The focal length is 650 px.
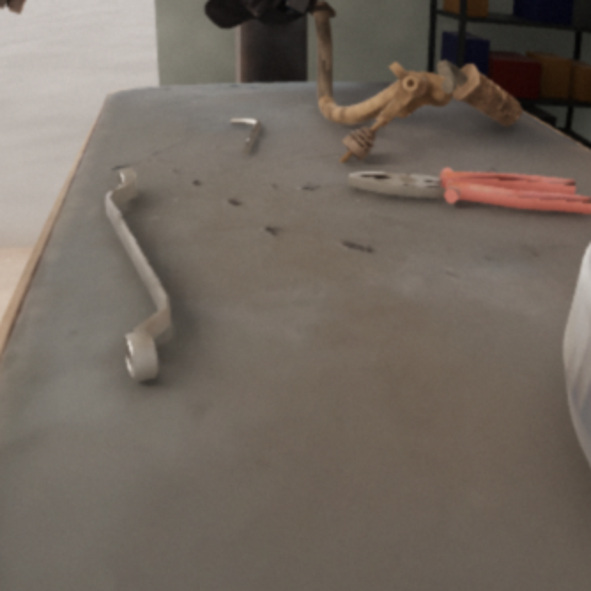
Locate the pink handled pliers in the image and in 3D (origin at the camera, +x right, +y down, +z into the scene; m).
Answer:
[414, 186], at (0.099, -0.087, 0.523)

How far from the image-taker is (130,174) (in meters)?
0.50

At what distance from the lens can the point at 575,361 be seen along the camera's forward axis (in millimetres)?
259

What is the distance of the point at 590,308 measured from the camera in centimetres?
24.8

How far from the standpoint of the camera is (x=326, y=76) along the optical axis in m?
0.79

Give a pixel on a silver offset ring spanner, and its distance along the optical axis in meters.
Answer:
[144,356], 0.296 meters

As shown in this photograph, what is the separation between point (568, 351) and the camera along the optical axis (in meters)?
0.27
